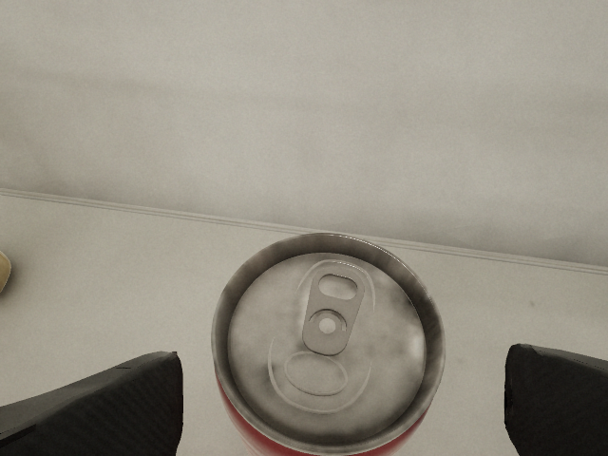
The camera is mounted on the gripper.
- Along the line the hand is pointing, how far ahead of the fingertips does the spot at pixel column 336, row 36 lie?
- 102 millimeters
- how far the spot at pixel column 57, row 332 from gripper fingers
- 227 millimeters
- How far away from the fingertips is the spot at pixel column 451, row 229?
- 210 millimeters
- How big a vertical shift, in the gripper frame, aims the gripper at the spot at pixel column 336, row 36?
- up by 127 millimeters
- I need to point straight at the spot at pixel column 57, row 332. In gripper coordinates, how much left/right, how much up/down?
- left by 165 millimeters, then down by 35 millimeters
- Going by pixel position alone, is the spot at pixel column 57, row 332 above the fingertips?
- yes
